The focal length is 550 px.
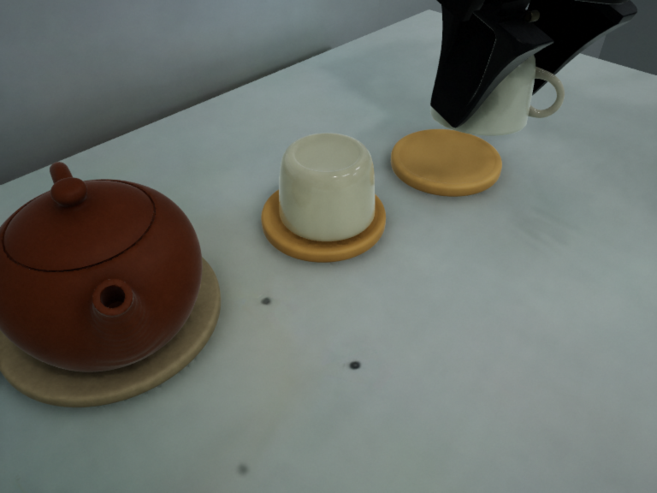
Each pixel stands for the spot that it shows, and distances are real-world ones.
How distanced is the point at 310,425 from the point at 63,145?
27.8 centimetres

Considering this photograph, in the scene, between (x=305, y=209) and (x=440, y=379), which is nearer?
(x=440, y=379)

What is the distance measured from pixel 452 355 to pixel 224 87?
313 mm

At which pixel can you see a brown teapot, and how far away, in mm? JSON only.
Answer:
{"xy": [77, 320], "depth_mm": 202}

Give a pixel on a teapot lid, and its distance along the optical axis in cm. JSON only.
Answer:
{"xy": [43, 239], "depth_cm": 20.7}

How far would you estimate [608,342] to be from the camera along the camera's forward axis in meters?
0.260

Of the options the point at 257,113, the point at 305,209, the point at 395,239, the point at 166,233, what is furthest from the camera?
the point at 257,113

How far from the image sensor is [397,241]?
31.5 centimetres

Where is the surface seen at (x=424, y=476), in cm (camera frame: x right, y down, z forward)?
(3.7, 8.9, 21.2)

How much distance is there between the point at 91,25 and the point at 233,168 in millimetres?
130

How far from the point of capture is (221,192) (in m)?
0.352

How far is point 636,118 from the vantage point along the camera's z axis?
1.384 feet

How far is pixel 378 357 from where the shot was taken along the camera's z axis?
0.255 meters

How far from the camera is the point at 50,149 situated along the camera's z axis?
38.0 centimetres

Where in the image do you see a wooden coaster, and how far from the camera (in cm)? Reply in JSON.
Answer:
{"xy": [421, 153], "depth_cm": 37.3}

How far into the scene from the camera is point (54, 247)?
205mm

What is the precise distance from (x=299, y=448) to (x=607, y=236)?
0.216 m

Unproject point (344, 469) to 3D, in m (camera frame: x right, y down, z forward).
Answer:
(0.006, 0.087, 0.215)

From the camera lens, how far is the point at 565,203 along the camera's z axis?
342 mm
